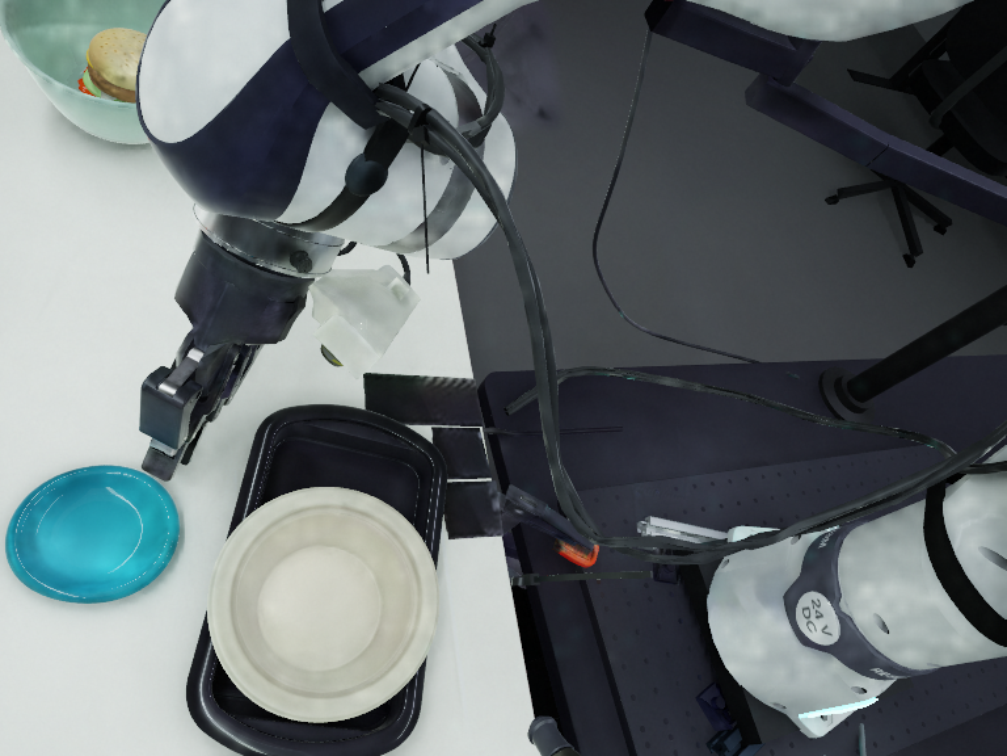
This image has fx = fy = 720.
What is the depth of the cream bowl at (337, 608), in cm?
48.0
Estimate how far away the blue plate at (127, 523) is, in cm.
49.4
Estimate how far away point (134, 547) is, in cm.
49.5
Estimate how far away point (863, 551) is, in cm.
52.4
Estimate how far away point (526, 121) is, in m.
2.157
